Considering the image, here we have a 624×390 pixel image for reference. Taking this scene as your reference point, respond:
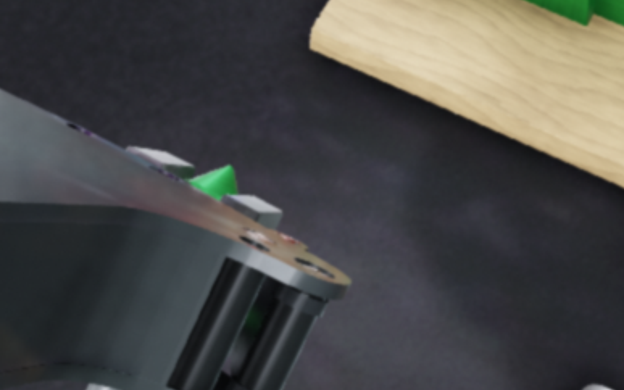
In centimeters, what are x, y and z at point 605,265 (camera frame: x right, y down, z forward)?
(7.6, 1.8, 38.9)

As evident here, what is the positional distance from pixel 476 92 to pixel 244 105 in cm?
6.3

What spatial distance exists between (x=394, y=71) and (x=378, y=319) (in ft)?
0.232

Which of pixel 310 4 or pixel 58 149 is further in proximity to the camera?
pixel 310 4

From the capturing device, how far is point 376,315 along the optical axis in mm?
378

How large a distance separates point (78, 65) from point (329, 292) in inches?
8.79

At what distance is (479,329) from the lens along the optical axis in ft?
1.238

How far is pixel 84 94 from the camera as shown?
40.7cm

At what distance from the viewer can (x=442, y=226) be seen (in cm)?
39.2

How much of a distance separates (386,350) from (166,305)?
0.584 ft

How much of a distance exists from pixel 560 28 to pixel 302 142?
7.7 cm

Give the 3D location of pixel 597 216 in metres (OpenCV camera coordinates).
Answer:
(0.075, 0.006, 0.396)

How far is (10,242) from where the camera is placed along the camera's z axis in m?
0.163

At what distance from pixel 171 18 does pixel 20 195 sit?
263 millimetres

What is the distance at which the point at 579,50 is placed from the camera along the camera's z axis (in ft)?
1.339

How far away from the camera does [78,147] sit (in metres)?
0.217

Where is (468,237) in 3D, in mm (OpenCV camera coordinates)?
(41, 11, 391)

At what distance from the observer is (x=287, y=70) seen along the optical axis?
41.5 centimetres

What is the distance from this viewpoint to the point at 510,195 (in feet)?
1.306
